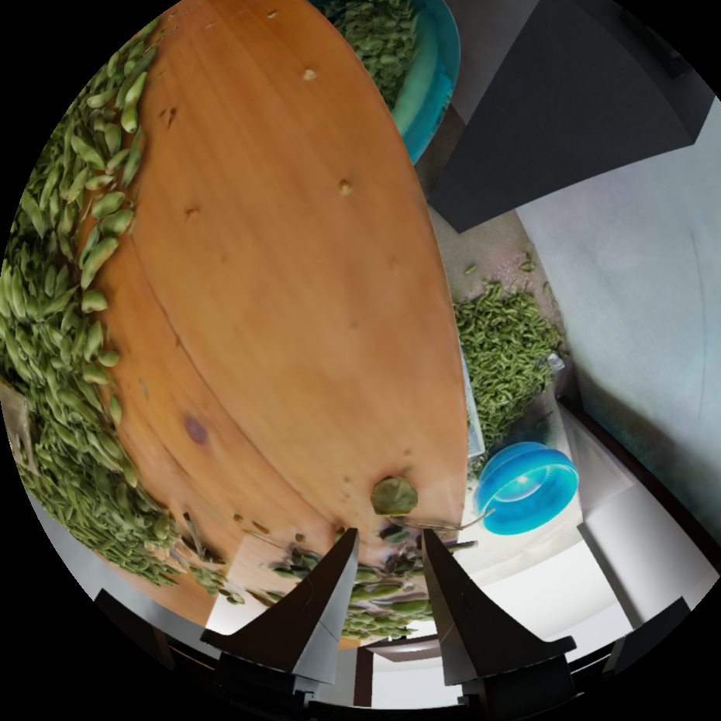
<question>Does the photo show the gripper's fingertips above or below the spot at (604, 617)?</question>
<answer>Above.</answer>
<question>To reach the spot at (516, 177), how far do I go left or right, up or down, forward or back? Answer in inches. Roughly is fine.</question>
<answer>7 in to the right, 9 in up and 11 in forward.</answer>
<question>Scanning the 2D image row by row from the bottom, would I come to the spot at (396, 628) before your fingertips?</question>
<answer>Yes.</answer>
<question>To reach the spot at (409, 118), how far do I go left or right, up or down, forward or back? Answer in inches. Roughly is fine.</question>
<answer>0 in to the right, 8 in up and 4 in forward.</answer>
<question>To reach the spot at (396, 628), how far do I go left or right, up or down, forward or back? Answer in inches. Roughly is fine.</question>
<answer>0 in to the right, 9 in down and 0 in forward.</answer>
